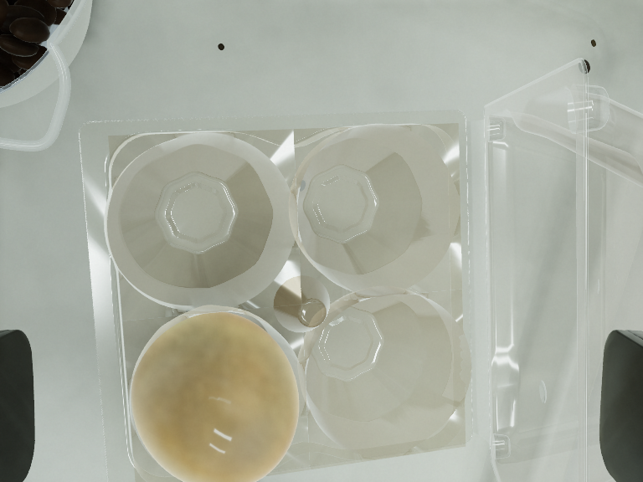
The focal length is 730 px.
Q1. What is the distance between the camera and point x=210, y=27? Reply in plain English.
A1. It's roughly 229 millimetres from the lens.

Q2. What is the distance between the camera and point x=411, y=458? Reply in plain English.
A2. It's roughly 261 millimetres from the lens.

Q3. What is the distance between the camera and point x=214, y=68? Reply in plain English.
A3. It's roughly 230 millimetres from the lens.

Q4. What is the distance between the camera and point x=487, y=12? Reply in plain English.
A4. It's roughly 250 millimetres from the lens.

